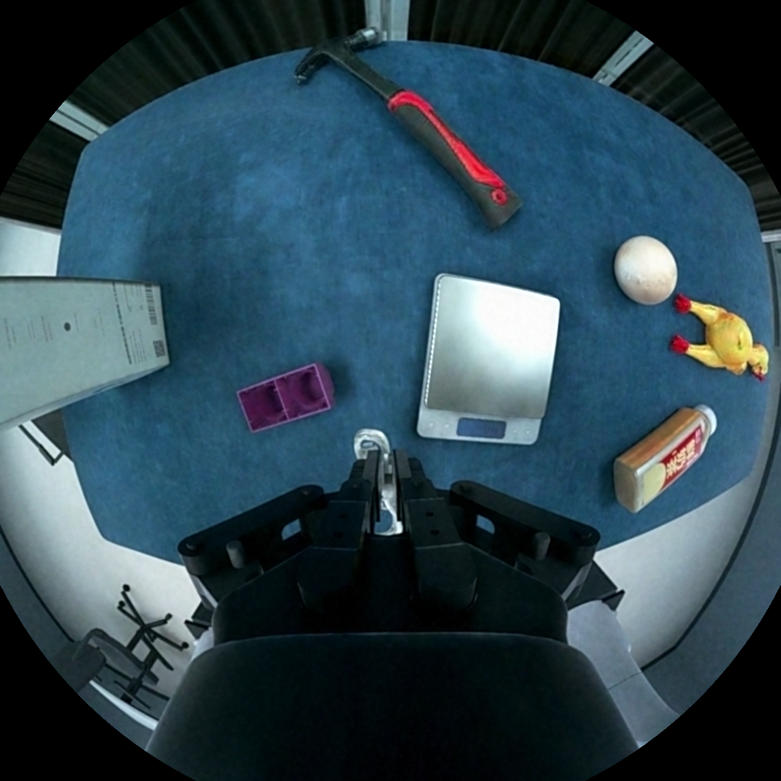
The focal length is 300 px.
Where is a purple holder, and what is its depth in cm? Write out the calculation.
Pixel: (261, 413)
Endpoints: (280, 375), (295, 419)
Span in pixels = sqrt((295 - 280)^2 + (419 - 375)^2) = 46 px
Real span: about 3.1 cm
Distance = focal length * real span / span in pixels = 300 * 3.1 / 46 = 20.2 cm
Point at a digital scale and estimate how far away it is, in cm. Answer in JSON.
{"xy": [496, 356], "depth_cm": 21.0}
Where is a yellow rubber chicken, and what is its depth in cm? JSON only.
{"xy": [720, 340], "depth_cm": 19.3}
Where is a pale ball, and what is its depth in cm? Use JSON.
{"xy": [641, 266], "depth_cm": 17.0}
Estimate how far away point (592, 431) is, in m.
0.241
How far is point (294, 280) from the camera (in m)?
0.214
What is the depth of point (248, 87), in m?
0.173
